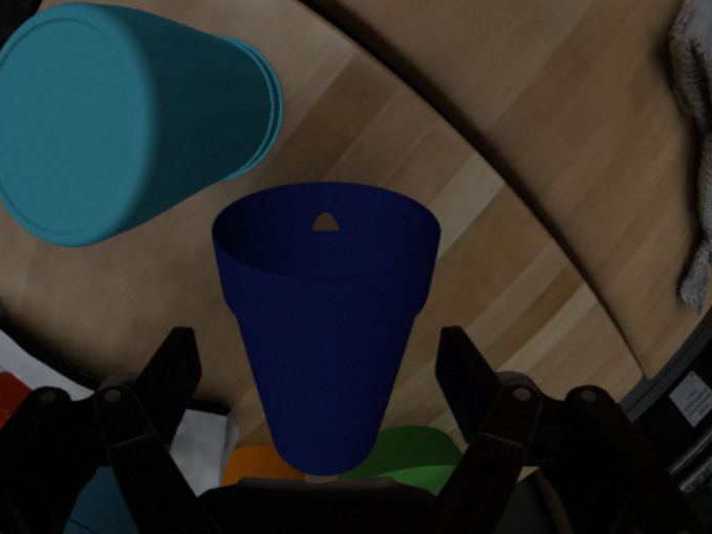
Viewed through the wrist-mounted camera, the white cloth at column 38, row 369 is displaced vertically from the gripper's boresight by 3.5 in down.
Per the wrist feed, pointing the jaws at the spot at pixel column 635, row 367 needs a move down.
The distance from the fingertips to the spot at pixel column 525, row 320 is 6.3 in.
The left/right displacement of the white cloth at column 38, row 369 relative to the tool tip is 8.9 in to the left.
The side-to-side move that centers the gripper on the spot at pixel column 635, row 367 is 12.2 in to the right.
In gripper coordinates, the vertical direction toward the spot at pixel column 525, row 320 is down.
